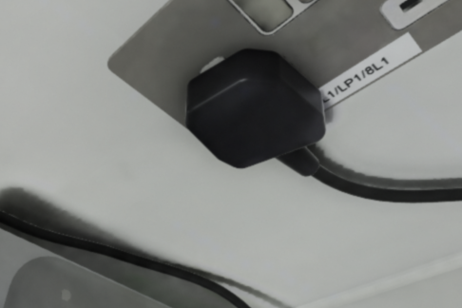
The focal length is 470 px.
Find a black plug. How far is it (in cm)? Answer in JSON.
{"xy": [252, 103], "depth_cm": 18.4}
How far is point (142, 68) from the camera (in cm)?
19.7
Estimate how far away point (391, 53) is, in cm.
18.5
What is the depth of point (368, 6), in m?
0.171
